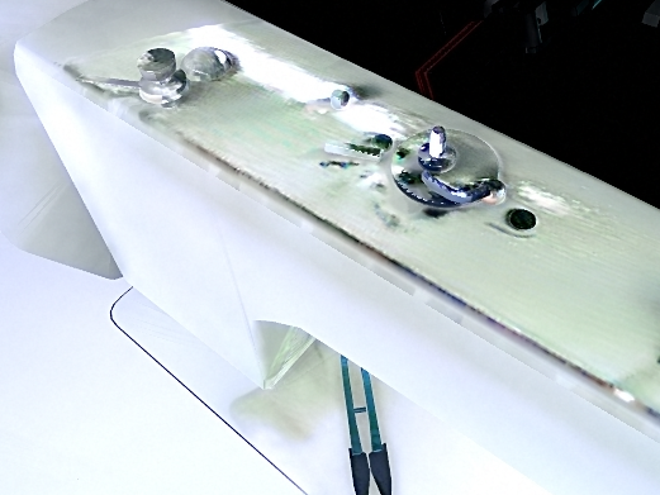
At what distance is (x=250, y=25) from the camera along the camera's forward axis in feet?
1.173

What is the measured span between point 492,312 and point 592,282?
39 mm

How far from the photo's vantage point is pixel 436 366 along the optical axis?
0.261 meters

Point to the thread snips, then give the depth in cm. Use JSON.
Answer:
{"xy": [380, 470], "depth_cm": 43.2}

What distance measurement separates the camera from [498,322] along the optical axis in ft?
0.746

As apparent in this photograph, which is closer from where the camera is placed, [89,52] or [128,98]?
[128,98]

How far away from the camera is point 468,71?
0.397 meters

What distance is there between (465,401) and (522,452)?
29mm

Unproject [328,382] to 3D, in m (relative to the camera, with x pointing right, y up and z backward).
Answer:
(0.000, -0.097, -0.478)

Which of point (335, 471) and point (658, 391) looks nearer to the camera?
point (658, 391)

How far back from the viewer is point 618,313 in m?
0.224

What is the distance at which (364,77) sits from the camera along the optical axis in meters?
0.321

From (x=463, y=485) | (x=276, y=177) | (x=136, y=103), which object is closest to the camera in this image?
(x=276, y=177)

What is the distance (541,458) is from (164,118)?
224mm

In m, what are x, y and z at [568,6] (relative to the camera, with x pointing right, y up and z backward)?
(0.163, 0.164, -0.418)

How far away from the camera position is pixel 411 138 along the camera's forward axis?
0.281m

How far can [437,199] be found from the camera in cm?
25.8

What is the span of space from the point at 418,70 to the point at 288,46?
9.0 cm
